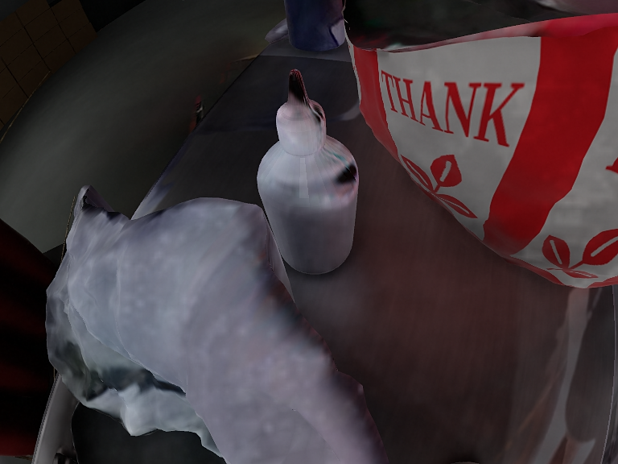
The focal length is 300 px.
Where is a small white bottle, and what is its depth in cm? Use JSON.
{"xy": [323, 198], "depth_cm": 12.2}
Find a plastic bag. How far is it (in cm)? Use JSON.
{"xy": [208, 345], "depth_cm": 6.9}
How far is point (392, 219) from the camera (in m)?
0.203
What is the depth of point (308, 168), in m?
0.118
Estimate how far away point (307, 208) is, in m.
0.123
